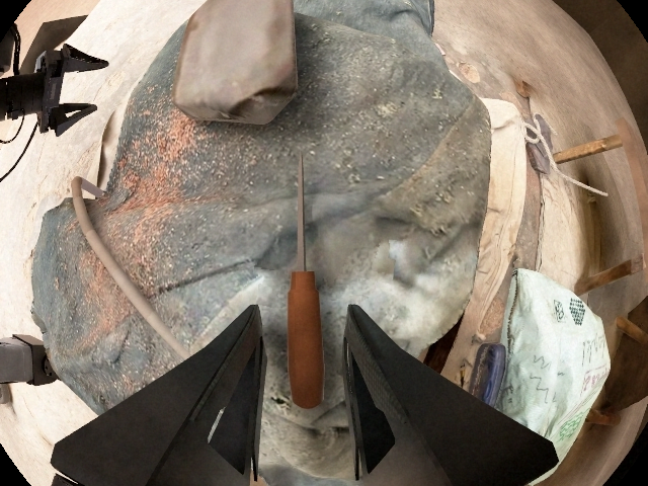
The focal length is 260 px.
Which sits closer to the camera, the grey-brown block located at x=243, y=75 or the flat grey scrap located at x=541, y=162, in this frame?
the grey-brown block

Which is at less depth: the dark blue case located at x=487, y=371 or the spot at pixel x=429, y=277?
the spot at pixel x=429, y=277

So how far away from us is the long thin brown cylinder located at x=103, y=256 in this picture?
10.0 cm

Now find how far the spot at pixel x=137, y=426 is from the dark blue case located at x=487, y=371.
51.6 cm

